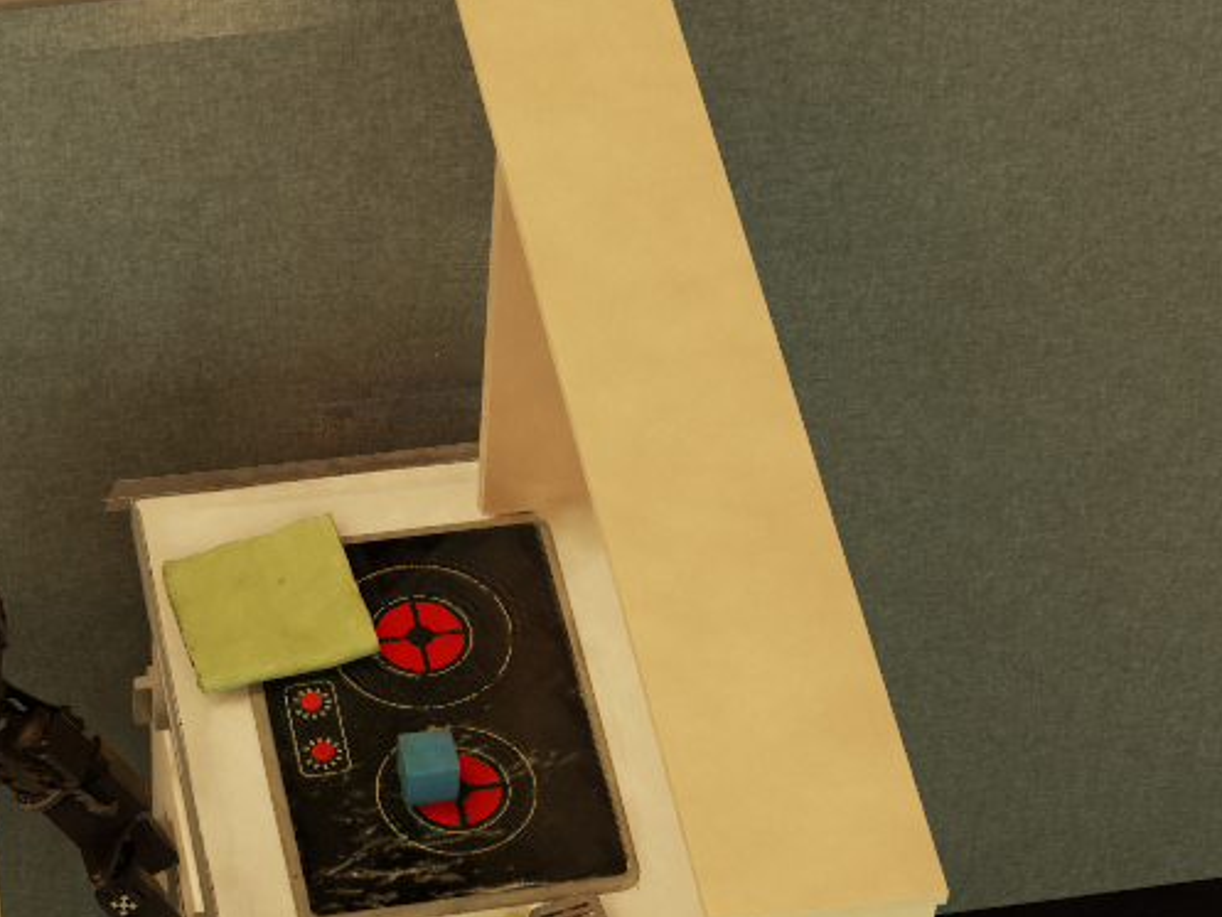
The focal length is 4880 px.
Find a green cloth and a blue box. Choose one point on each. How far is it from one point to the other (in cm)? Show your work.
Green cloth: at (217, 608), depth ~ 283.7 cm
Blue box: at (438, 760), depth ~ 274.5 cm
Gap in the image plane ~ 15.5 cm
Depth gap = 283.7 - 274.5 = 9.2 cm
Distance = sqrt(gap in the image plane**2 + depth gap**2) = sqrt(15.5**2 + 9.2**2) = 18.0 cm
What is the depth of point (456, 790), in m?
2.758
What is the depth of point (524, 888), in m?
2.728
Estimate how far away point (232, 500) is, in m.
2.907
